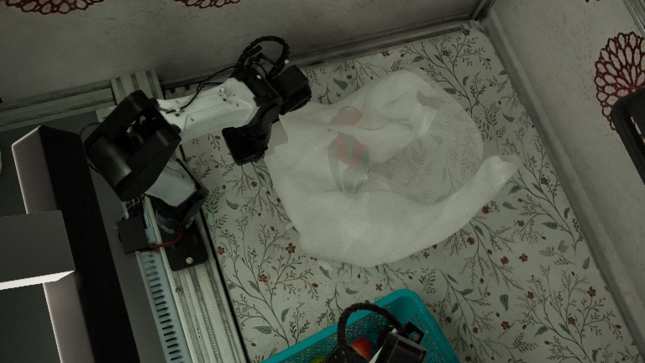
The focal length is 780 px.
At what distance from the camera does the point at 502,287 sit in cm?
149.6

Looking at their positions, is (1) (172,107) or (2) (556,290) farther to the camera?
(2) (556,290)

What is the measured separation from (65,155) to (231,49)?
111.2 cm

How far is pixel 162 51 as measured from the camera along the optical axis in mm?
1511

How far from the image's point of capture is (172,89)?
1.594 m

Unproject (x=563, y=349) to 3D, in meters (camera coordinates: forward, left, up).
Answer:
(1.469, -0.450, -0.314)

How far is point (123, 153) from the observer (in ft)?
3.449

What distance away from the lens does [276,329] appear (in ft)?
4.592

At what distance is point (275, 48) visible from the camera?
164.6cm

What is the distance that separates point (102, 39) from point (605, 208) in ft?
3.330

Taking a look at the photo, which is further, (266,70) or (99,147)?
(266,70)

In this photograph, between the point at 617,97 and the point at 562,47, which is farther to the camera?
the point at 562,47

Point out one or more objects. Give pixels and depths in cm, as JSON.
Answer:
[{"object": "white plastic bag", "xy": [327, 215], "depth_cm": 135.7}]

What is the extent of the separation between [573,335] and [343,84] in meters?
0.665

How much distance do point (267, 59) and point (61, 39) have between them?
1.293ft

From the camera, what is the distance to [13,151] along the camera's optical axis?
509 mm

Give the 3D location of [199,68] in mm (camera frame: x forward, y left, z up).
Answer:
(1612, 253, 232)

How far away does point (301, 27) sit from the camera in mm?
1608
